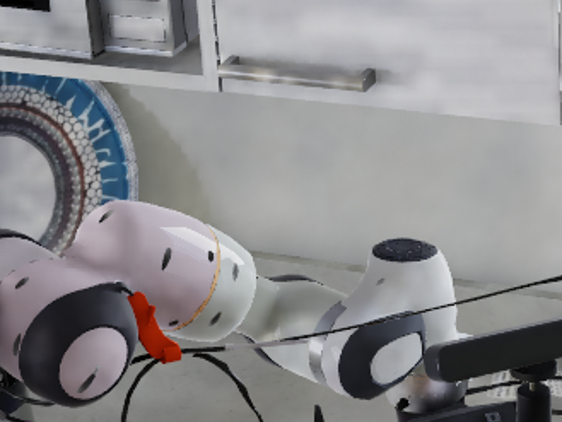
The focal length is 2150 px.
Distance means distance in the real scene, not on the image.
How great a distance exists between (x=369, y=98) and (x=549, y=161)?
0.44m

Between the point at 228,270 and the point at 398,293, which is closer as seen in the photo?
the point at 228,270

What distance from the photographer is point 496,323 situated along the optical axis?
109.46 inches

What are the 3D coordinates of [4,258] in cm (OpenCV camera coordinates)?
(-24.6, 4.3, 192.3)

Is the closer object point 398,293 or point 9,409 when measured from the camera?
point 398,293

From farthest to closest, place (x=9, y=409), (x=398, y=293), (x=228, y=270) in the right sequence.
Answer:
1. (x=9, y=409)
2. (x=398, y=293)
3. (x=228, y=270)

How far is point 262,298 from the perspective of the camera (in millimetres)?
2196

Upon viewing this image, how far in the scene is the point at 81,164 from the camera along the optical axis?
9.529ft

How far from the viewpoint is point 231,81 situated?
7.783 ft

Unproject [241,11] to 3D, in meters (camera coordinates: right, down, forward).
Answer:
(-0.042, -0.215, 2.329)

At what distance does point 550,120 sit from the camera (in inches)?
87.67

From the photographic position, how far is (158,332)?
6.280 feet

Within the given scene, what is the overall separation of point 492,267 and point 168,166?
1.547ft

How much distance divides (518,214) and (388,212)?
18.0 centimetres

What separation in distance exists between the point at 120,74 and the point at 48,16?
0.337ft

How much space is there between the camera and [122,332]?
6.135 feet

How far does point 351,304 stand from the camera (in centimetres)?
217.2

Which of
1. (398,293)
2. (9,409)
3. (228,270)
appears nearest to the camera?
(228,270)

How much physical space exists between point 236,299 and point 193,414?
2.493ft

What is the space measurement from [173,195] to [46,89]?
223 millimetres

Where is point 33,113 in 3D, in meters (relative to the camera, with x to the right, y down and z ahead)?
(-0.336, -0.132, 2.940)

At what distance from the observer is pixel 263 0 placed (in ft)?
7.59
